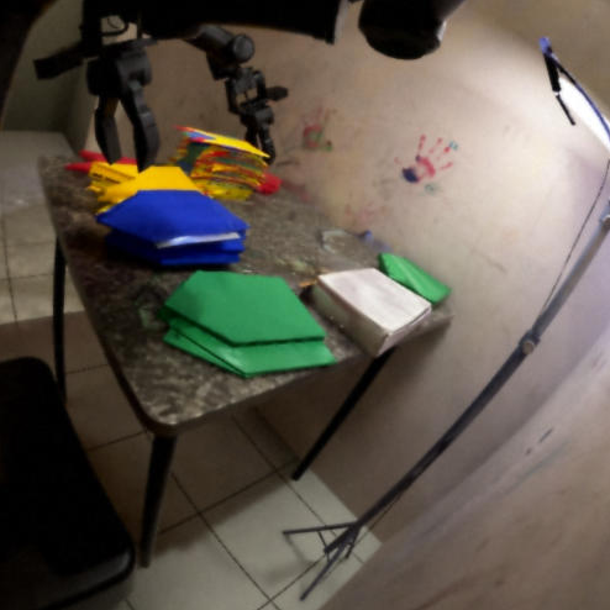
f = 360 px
1. Please determine how far apart the ring lamp stand at 535,332 and the thick white book at 380,320 are.
23.9 cm
2. Please tell me the depth of the ring lamp stand at 535,332 as seen from the camera.
45.7 cm
3. In this picture, how far from the camera is point 324,471?
112.8 cm
4. Is it point 558,26 or point 150,390 that's closer to the camera?
point 150,390
